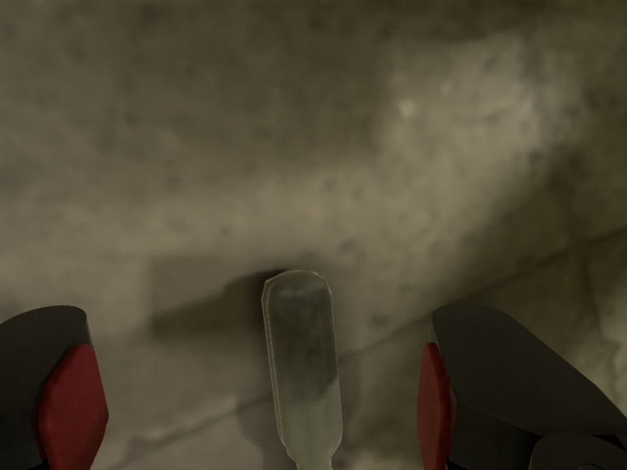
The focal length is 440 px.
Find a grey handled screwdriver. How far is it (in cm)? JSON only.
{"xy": [286, 322], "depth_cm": 17.1}
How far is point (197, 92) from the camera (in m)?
0.172
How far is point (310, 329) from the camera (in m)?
0.170
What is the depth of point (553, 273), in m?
0.222
